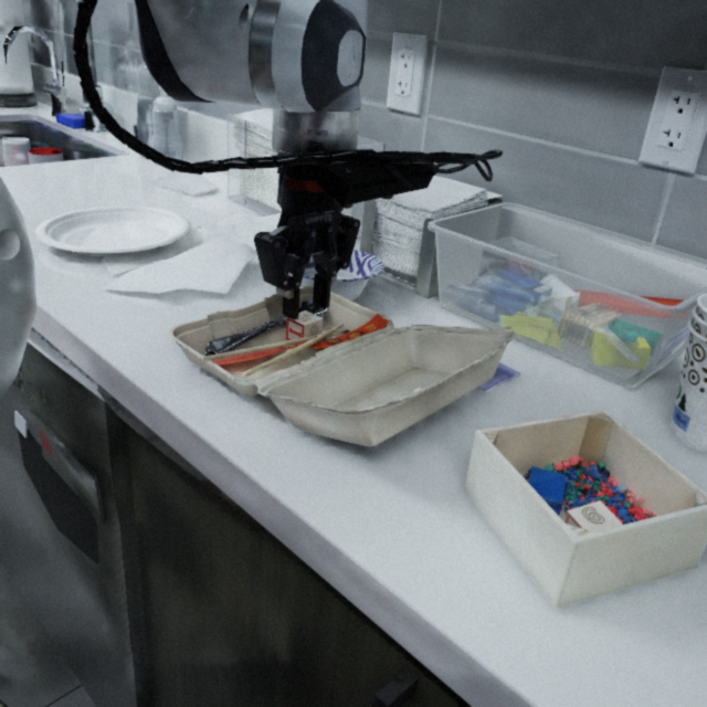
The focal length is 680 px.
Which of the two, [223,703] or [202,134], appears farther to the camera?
[202,134]

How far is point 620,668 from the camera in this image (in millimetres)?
436

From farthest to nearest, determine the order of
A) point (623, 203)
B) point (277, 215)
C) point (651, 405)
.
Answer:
point (277, 215) → point (623, 203) → point (651, 405)

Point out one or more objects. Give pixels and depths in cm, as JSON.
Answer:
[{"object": "wooden box", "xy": [682, 505], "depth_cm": 52.1}, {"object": "metal spoon", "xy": [213, 346], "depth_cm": 74.4}, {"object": "white napkin", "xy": [202, 274], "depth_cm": 92.8}, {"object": "white plate", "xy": [108, 221], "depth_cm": 112.0}]

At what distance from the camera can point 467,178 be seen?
1.059 meters

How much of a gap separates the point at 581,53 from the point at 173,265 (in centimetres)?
61.3

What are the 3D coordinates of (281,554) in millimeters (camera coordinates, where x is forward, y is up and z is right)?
(614, -181, -65)

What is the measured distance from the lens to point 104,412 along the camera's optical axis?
0.775 metres

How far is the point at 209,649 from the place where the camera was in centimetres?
80.1

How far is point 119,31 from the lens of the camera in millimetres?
1664

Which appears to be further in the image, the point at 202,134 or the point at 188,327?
the point at 202,134

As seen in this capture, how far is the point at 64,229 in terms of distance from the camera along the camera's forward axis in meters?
1.064

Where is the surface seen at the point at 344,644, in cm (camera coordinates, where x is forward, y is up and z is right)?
(58.0, -24.8, -0.8)

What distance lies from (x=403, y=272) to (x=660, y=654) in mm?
623

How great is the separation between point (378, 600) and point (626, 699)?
0.171m

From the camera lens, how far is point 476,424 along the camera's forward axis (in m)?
0.675

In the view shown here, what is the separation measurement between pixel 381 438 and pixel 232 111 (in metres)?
1.074

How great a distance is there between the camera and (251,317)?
31.29 inches
